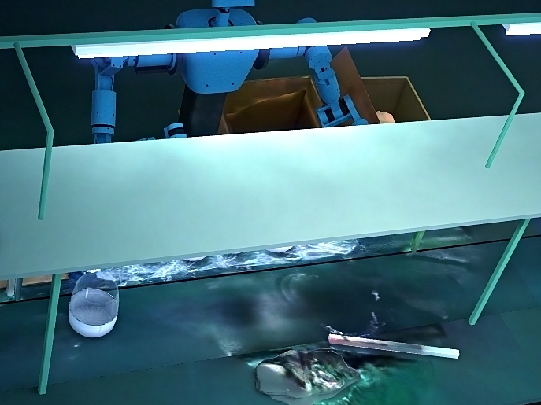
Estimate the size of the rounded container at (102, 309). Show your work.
Actual span ≈ 21.8 cm
Edge pixels: (89, 337), (98, 272)
Span in the image = √((98 - 89)² + (337 - 272)²) = 66 px
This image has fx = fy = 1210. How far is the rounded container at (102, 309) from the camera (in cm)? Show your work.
Depth = focal length × actual span / span in the image = 1210 × 21.8 / 66 = 399.7 cm
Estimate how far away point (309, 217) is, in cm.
381.9
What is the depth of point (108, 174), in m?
3.697
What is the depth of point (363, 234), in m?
3.841
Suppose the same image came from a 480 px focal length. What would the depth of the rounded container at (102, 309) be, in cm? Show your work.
Depth = focal length × actual span / span in the image = 480 × 21.8 / 66 = 158.5 cm
